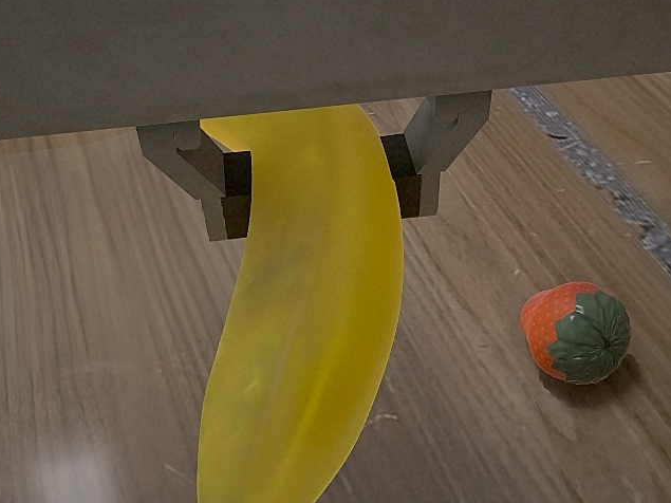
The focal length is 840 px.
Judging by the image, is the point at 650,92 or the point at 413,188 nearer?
the point at 413,188

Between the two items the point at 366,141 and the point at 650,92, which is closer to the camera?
the point at 366,141

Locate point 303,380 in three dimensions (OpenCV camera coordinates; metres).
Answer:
(-0.006, 0.025, 0.162)

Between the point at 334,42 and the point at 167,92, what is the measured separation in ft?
0.120

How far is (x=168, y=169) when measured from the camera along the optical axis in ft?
0.666

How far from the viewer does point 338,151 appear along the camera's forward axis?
20.6cm

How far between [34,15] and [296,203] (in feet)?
0.221

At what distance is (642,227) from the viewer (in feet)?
1.397

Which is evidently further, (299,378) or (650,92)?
(650,92)

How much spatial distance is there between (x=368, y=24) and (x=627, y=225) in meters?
0.294

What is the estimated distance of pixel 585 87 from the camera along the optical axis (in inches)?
20.21

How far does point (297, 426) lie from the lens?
0.159 metres

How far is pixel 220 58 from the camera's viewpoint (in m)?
0.174

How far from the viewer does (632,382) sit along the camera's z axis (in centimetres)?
36.0

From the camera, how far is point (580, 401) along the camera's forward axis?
0.354 m

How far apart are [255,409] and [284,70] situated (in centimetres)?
7.0

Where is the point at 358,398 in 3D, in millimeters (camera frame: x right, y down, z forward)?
(5, 29, 168)

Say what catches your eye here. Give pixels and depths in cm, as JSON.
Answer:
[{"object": "yellow banana", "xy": [315, 275], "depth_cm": 17.6}]
